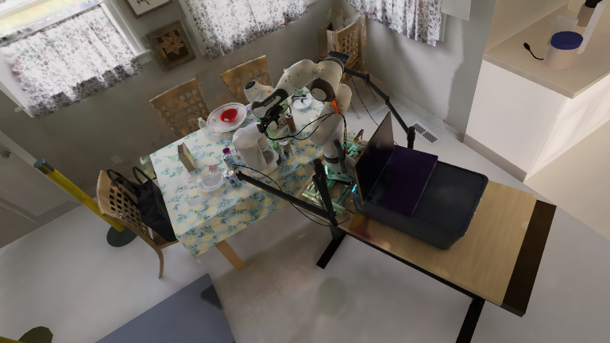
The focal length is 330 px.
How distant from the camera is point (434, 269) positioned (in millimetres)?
1514

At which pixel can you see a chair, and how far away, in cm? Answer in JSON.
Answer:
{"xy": [357, 65], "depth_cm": 337.5}

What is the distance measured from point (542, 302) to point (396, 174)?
139.9cm

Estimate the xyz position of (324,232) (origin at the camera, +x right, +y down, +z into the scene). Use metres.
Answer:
(0.161, 0.502, 2.695)

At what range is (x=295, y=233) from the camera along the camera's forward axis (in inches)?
108.11

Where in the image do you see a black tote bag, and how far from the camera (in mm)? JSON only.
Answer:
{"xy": [148, 197], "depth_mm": 2202}

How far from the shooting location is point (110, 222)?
116.21 inches

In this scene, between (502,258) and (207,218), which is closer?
(502,258)

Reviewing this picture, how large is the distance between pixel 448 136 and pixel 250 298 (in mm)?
2268

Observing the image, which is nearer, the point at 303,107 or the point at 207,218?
the point at 207,218

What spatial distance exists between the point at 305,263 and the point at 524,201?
1542mm

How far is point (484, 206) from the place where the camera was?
5.453ft

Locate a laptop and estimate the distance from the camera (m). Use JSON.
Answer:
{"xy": [401, 175], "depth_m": 1.598}

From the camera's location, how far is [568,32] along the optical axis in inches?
77.54

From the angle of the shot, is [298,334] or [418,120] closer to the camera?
[298,334]

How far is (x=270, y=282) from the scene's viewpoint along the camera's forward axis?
2.517 m

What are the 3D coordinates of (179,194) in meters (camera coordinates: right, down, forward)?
(-0.865, 0.156, 2.255)

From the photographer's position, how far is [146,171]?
2.854 metres

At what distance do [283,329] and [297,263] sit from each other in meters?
0.484

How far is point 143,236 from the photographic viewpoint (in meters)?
2.331
